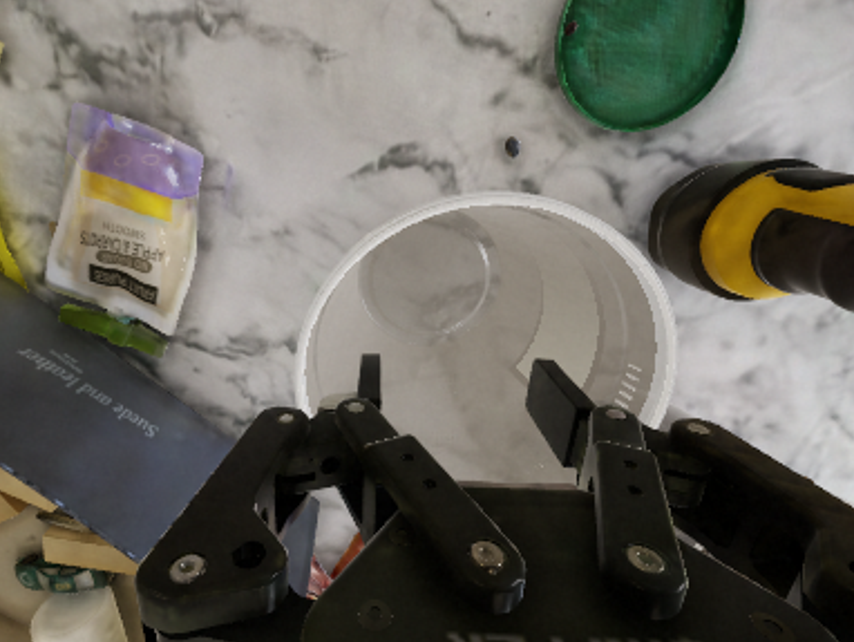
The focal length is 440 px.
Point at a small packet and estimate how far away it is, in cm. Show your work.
Location: (117, 238)
Edge pixels: (111, 317), (143, 125)
Apparent span = √((143 - 111)² + (317 - 125)²) = 195 px
Actual span ≈ 11.0 cm
Depth = focal length · actual span / apparent span = 440 · 11.0 / 195 = 24.8 cm
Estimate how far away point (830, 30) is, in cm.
21.7
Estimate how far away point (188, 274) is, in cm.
25.2
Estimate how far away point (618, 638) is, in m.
0.066
